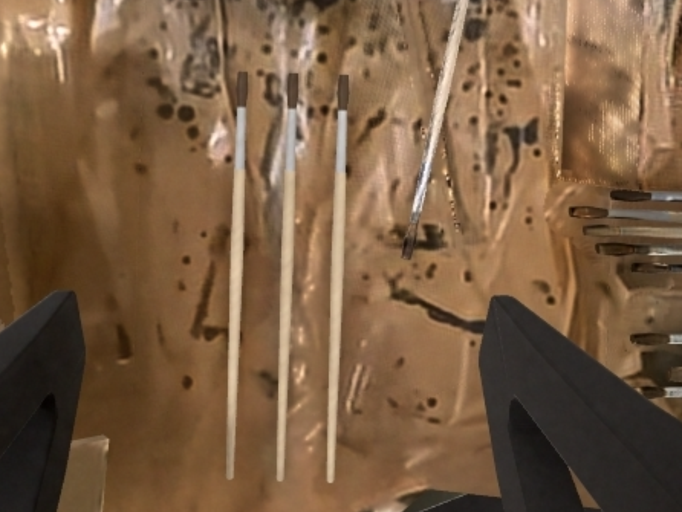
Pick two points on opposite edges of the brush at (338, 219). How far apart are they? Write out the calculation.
Actual span ~ 17.7 cm
Opposite edges: (330, 482), (343, 75)
Span in pixels = sqrt((343 - 330)**2 + (482 - 75)**2) = 407 px
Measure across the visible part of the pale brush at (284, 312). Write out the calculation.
Actual span ~ 17.7 cm
Opposite edges: (280, 481), (292, 73)
Span in pixels = sqrt((292 - 280)**2 + (481 - 73)**2) = 408 px
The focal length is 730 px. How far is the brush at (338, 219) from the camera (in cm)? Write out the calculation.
Depth = focal length * actual span / span in pixels = 730 * 17.7 / 407 = 31.7 cm
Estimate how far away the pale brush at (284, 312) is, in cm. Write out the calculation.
Depth = focal length * actual span / span in pixels = 730 * 17.7 / 408 = 31.7 cm
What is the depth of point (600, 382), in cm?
8.0
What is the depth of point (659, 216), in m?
0.315
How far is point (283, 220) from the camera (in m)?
0.316
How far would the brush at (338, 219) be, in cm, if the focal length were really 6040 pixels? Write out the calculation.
Depth = focal length * actual span / span in pixels = 6040 * 17.7 / 407 = 262.7 cm
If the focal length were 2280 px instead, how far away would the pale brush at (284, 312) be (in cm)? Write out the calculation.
Depth = focal length * actual span / span in pixels = 2280 * 17.7 / 408 = 98.9 cm
